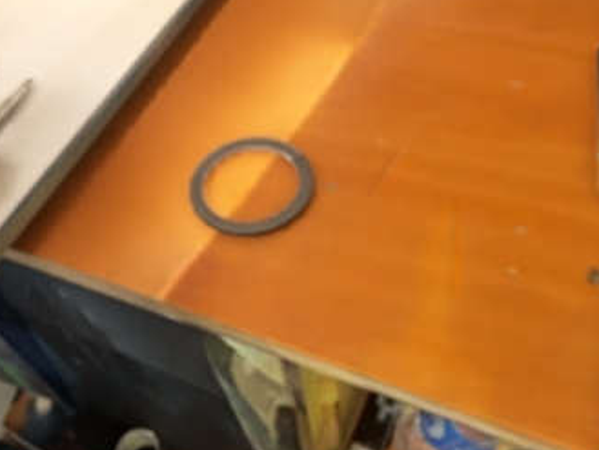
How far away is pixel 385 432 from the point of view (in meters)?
0.897

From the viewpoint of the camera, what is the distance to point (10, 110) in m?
0.582

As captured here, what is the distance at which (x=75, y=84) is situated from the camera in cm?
59.5

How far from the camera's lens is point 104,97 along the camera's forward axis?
581 mm
